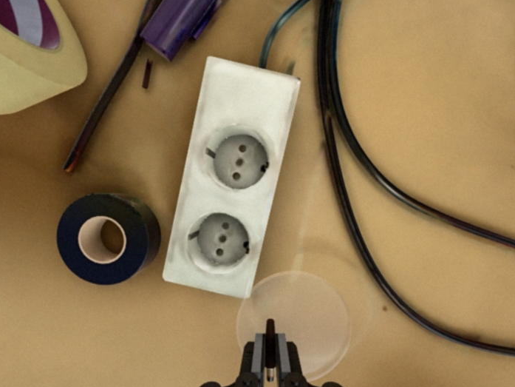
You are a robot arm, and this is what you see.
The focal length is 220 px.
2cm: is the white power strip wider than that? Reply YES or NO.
YES.
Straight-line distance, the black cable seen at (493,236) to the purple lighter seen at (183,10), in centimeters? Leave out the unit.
28.6
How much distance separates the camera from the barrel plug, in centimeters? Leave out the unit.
15.1
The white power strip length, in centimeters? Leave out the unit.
13.9
